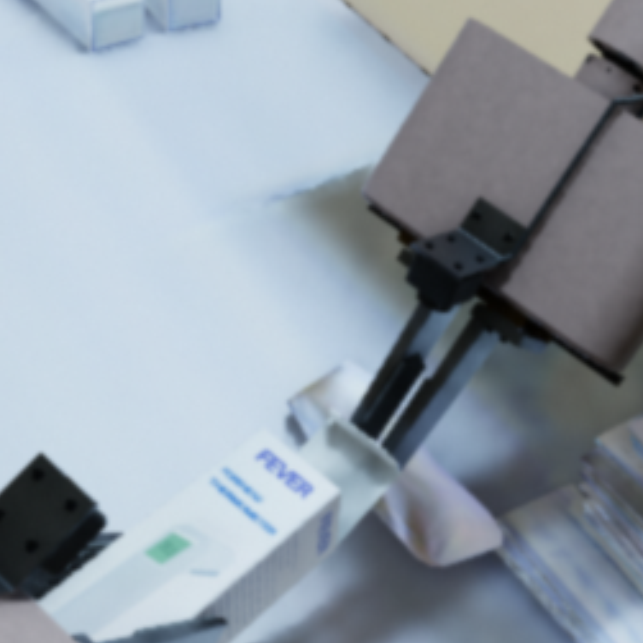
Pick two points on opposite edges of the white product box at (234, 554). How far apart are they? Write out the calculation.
Actual size ≈ 6.0 cm
Opposite edges: (184, 489), (272, 604)
Size in the image = √((272 − 184)² + (604 − 489)²) = 145 px
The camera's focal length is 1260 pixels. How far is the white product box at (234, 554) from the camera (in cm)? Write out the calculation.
Distance from the camera = focal length × actual size ÷ size in the image = 1260 × 6.0 ÷ 145 = 52.1 cm
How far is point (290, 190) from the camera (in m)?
0.882
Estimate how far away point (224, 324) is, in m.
0.777
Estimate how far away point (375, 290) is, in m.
0.824
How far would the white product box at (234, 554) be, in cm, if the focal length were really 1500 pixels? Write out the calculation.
Distance from the camera = focal length × actual size ÷ size in the image = 1500 × 6.0 ÷ 145 = 62.1 cm
